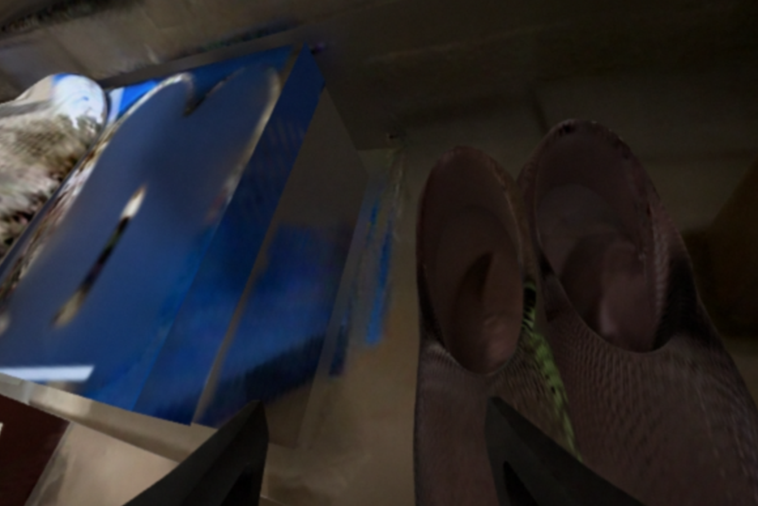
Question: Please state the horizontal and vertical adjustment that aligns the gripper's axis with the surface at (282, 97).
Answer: Left: 59 millimetres, up: 76 millimetres

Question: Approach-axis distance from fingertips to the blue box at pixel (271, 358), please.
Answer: Approximately 123 millimetres

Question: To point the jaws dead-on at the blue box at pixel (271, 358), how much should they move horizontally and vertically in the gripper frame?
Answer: Left: 63 millimetres, down: 80 millimetres

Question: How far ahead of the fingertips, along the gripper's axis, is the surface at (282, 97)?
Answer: Approximately 198 millimetres

